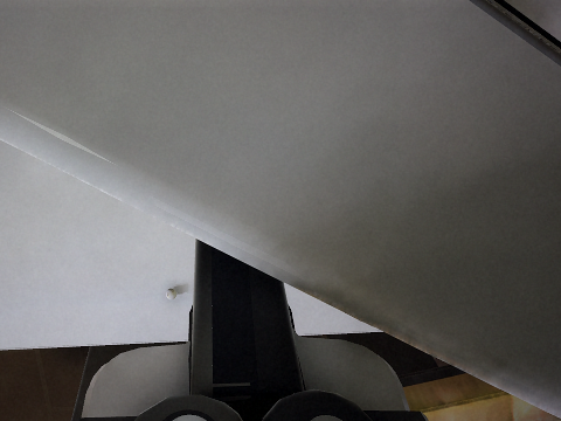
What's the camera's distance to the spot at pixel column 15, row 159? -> around 15 inches
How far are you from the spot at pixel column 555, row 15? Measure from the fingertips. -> around 13 inches
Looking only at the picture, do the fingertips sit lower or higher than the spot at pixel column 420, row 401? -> higher
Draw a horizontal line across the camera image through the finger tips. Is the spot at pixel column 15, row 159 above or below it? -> above
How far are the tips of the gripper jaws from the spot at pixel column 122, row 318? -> around 13 inches
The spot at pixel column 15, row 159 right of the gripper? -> no
